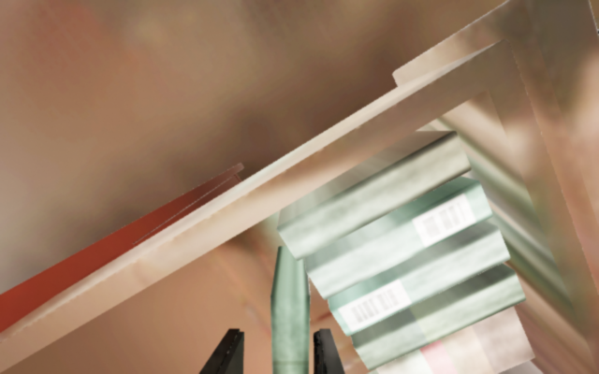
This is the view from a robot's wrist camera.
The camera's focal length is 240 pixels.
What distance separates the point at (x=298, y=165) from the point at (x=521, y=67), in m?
Looks like 0.083 m.
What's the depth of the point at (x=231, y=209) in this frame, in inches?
I'd say 3.6 in.
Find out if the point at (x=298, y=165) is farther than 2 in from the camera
yep
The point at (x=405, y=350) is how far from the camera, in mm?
125 mm, roughly.
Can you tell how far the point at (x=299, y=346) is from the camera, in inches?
Depth: 4.9 in.
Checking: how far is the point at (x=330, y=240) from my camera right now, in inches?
It's 4.3 in away.
